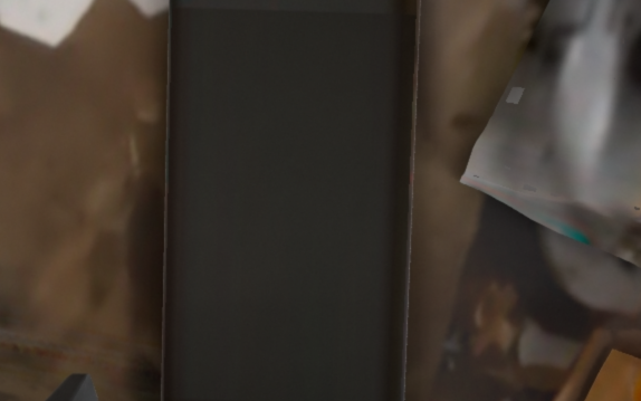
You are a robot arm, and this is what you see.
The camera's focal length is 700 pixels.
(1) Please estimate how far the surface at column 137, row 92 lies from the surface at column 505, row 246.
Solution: 13.5 centimeters.
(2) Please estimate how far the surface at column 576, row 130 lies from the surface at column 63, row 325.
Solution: 18.1 centimeters.
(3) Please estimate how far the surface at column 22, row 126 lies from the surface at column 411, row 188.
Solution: 13.3 centimeters.
